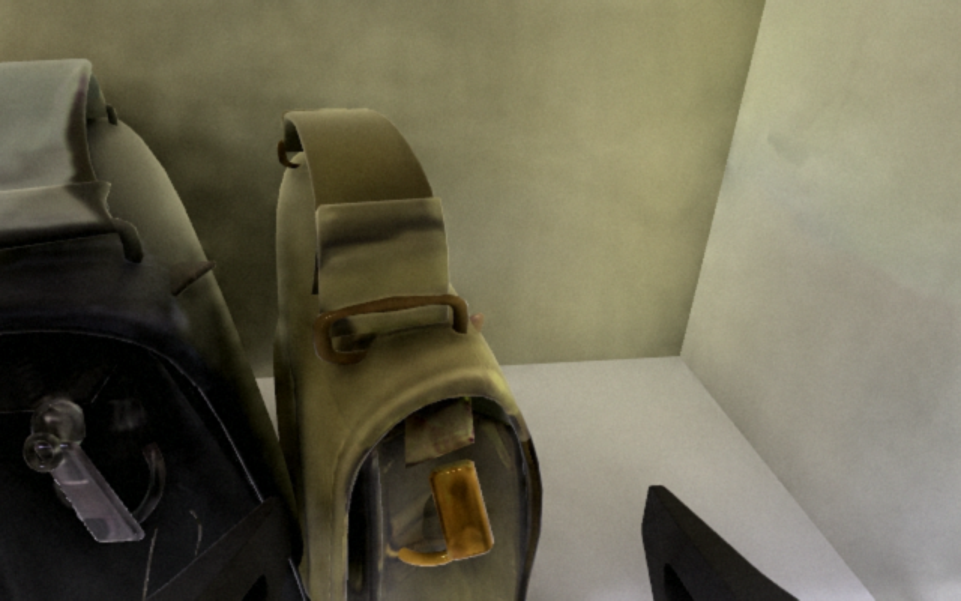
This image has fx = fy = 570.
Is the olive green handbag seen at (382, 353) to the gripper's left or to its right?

Left.

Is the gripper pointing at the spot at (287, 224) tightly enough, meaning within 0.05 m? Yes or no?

No.

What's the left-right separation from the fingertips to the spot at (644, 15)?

Right: 8.7 cm.

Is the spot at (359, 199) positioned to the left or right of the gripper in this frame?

Left.

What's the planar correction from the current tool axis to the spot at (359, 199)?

Left: 2.4 cm, then up: 5.9 cm.

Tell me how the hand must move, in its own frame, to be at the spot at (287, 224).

Left: 6.5 cm, then up: 2.8 cm, then forward: 10.4 cm.

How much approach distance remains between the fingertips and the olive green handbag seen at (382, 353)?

1.2 cm.

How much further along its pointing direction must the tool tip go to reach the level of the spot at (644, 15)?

23.7 cm.

